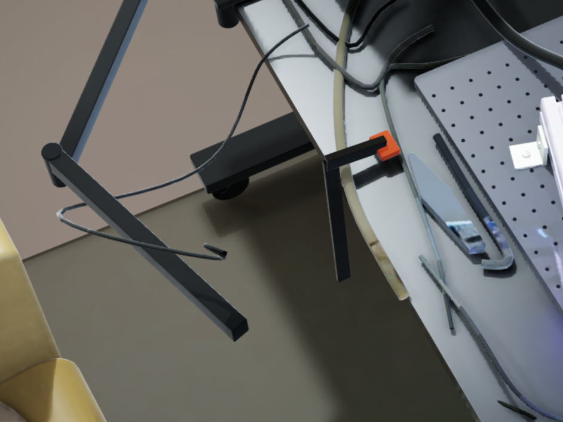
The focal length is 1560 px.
From the look of it, the cord seen at x=505, y=376 is 1.7 metres from the camera.
From the look of it, the spot at x=329, y=139 is 1.9 metres from the camera.
From the viewpoint of this photo, the spot at x=431, y=136 is 1.9 metres away.
